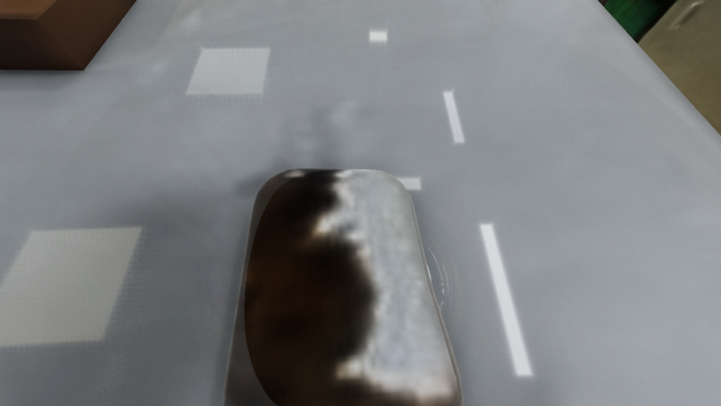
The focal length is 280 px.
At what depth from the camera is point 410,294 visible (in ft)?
0.237

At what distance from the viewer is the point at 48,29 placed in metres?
0.131

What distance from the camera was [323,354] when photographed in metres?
0.063

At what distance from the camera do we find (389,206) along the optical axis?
0.282ft

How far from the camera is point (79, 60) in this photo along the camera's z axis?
5.73 inches

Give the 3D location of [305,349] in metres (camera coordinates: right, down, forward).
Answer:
(-0.012, 0.033, 0.064)

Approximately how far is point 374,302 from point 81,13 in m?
0.210

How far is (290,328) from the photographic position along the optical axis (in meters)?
0.066

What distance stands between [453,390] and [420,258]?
0.032 meters

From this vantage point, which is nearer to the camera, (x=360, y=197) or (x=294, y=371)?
(x=294, y=371)

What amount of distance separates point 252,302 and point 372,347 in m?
0.032

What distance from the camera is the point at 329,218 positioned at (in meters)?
0.082

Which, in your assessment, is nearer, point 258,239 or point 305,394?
point 305,394

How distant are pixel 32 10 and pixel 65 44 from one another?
0.015 meters

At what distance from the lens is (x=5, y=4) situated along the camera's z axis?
131 mm

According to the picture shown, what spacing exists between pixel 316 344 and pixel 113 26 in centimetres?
22.1

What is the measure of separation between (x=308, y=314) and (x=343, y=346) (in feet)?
0.037

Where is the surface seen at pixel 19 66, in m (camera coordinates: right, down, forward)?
(-0.178, -0.071, 0.145)

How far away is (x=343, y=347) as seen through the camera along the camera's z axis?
64 millimetres

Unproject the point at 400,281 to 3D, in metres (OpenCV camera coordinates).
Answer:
(0.011, 0.021, 0.074)

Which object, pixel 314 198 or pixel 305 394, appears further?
pixel 314 198
